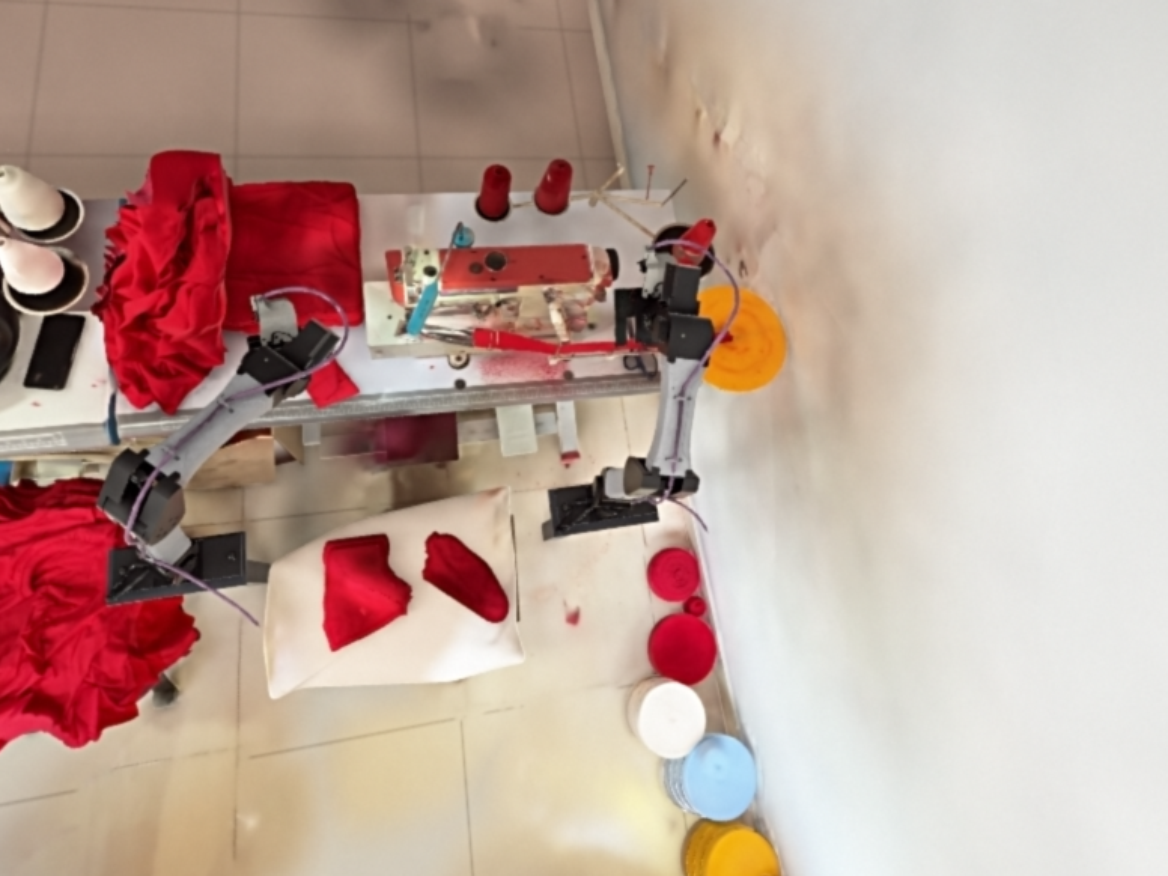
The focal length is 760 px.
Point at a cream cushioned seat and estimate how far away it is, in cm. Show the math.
Pixel: (459, 640)
Edges: (266, 603), (516, 579)
Span in pixels = sqrt((516 - 266)**2 + (603 - 579)**2) = 251 px
Actual span ~ 54.1 cm
Distance from the camera = focal length * actual span / span in pixels = 760 * 54.1 / 251 = 163.8 cm
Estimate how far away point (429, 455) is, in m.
2.233
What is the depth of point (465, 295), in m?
1.388
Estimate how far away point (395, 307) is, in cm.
153.0
